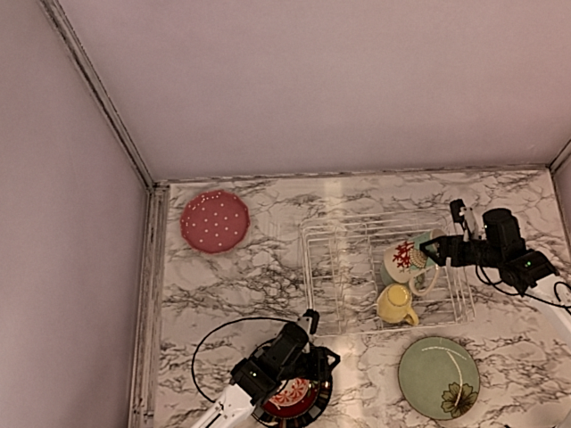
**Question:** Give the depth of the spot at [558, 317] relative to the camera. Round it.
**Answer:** 3 ft.

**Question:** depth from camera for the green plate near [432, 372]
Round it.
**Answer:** 4 ft.

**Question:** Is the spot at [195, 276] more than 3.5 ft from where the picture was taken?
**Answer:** Yes.

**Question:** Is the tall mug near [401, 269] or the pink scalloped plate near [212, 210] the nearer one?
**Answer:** The tall mug.

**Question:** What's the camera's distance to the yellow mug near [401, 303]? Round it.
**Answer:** 4 ft.

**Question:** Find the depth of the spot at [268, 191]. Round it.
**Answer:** 5 ft.

